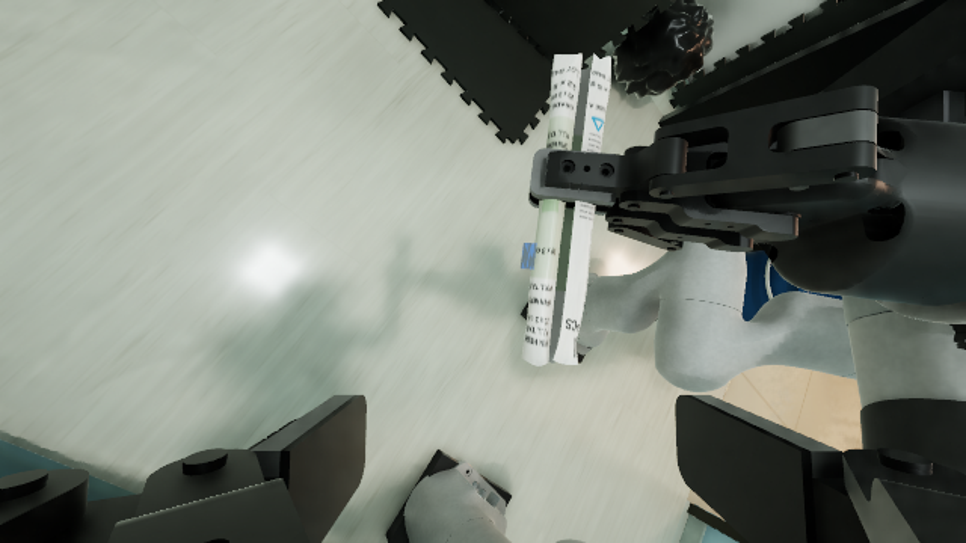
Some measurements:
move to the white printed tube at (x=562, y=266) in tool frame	Right 28 mm; up 50 mm; forward 68 mm
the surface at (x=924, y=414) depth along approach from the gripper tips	98 mm
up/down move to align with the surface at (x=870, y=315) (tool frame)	Up 24 mm
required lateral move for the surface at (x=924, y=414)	Right
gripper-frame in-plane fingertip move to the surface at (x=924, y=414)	Right 229 mm; down 27 mm
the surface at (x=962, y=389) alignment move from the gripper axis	Right 238 mm; down 12 mm
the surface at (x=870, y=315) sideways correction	Right 238 mm
